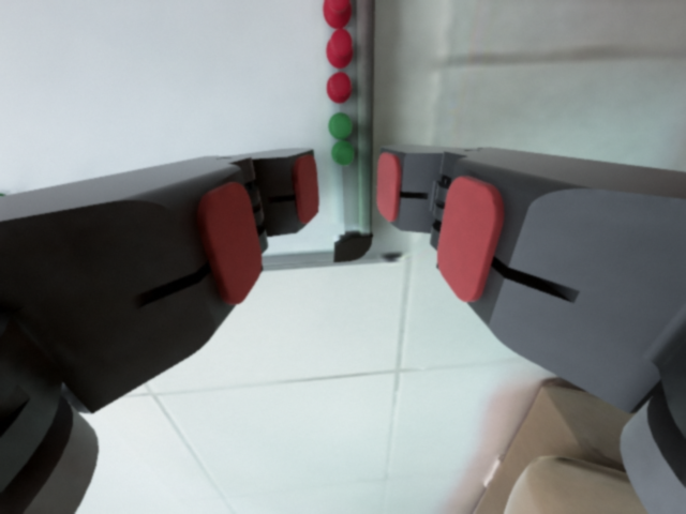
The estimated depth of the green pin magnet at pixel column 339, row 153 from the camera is 6 in.
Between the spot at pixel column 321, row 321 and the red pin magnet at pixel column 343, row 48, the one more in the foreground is the red pin magnet at pixel column 343, row 48.
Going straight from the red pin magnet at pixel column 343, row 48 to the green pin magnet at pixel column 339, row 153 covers 2 in.
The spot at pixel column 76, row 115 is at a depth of 6 in.
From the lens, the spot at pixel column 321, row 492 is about 19 in away.
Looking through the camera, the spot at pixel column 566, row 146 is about 8 in away.
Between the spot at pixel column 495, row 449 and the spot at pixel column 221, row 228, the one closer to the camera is the spot at pixel column 221, row 228.
